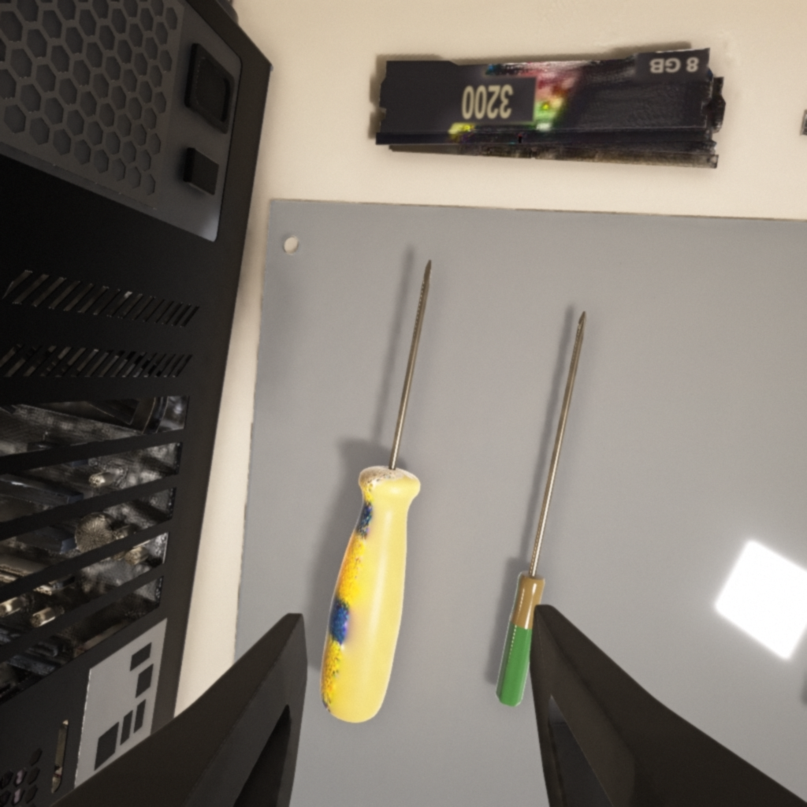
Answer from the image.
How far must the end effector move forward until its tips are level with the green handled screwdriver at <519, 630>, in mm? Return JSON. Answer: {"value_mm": 116}
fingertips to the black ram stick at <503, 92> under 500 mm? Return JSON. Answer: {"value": true}
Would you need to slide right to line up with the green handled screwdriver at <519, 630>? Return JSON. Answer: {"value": true}
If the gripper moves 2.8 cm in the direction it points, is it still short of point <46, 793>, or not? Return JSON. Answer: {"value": true}
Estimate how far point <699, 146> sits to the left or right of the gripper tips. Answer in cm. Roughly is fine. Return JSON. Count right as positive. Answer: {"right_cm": 11}
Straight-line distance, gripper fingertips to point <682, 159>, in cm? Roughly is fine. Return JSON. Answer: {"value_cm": 22}
